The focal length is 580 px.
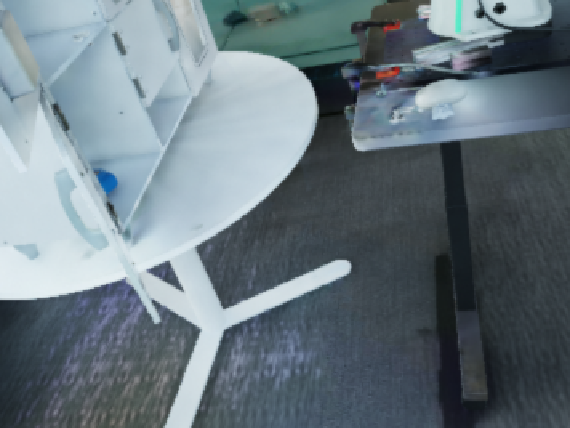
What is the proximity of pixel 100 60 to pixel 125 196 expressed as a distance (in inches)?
10.44

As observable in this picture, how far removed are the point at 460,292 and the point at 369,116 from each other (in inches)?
29.56

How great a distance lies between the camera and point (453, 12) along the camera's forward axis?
1.011 m

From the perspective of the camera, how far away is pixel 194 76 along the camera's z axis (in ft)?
4.639

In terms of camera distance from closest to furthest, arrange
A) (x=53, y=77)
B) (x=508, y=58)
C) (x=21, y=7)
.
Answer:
1. (x=53, y=77)
2. (x=508, y=58)
3. (x=21, y=7)

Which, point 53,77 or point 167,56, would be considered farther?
point 167,56

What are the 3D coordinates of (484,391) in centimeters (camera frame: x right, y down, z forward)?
(47.8, 42.4, 139.3)

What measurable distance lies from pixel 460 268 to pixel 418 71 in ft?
2.092

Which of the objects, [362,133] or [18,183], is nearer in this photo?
[362,133]

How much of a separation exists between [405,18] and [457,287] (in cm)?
71.1

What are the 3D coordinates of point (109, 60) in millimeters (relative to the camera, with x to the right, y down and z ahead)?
(-335, -294, 1096)

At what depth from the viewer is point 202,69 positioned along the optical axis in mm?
1471

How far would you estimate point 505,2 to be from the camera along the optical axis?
992mm

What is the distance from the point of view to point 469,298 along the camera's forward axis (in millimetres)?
1546

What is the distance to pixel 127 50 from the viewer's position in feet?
3.614

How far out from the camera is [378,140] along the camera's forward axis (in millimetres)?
920

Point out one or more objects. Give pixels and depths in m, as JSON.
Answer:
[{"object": "white mouse", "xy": [450, 93], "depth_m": 0.922}]

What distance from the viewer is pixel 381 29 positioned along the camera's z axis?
1250mm
